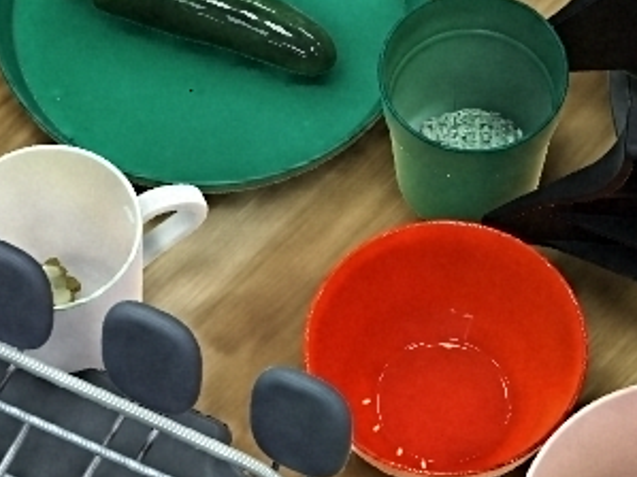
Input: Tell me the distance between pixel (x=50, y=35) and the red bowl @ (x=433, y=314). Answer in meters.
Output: About 0.21 m.
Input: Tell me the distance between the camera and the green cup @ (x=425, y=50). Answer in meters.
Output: About 1.36 m.
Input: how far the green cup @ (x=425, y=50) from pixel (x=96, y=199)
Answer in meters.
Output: About 0.15 m.
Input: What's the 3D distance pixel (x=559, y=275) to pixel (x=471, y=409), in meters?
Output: About 0.07 m.
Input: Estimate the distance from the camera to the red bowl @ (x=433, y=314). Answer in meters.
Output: About 1.35 m.
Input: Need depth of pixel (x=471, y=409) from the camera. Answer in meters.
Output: About 1.34 m.
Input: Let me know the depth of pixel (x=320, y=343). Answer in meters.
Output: About 1.32 m.
